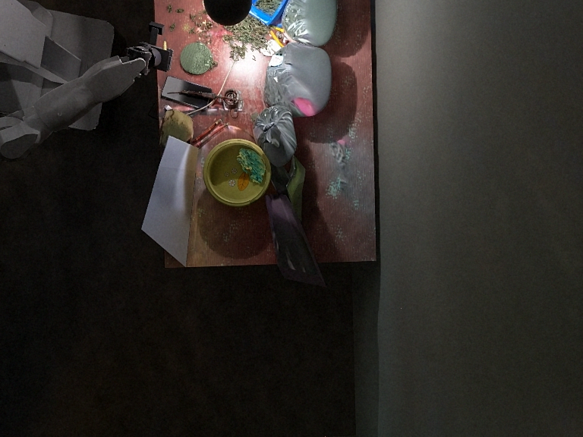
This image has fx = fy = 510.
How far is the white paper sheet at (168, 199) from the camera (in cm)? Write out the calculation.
Actual span ≈ 38.4 cm
Edge pixels: (163, 247), (175, 138)
Span in pixels = √((175 - 163)² + (247 - 138)²) = 110 px
Depth = focal length · actual span / span in pixels = 510 · 38.4 / 110 = 178.0 cm
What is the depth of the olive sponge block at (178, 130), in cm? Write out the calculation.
Actual span ≈ 10.9 cm
Edge pixels: (162, 127), (193, 133)
Span in pixels = √((193 - 162)² + (133 - 127)²) = 32 px
Depth = focal length · actual span / span in pixels = 510 · 10.9 / 32 = 173.7 cm
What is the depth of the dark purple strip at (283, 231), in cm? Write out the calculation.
Actual span ≈ 34.6 cm
Edge pixels: (269, 194), (304, 282)
Span in pixels = √((304 - 269)² + (282 - 194)²) = 95 px
Depth = focal length · actual span / span in pixels = 510 · 34.6 / 95 = 185.7 cm
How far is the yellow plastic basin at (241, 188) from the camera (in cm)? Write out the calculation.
Actual span ≈ 23.2 cm
Edge pixels: (202, 172), (271, 172)
Span in pixels = 271 - 202 = 69 px
Depth = focal length · actual span / span in pixels = 510 · 23.2 / 69 = 171.5 cm
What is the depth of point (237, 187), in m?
1.805
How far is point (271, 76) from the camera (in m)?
1.722
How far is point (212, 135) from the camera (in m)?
1.790
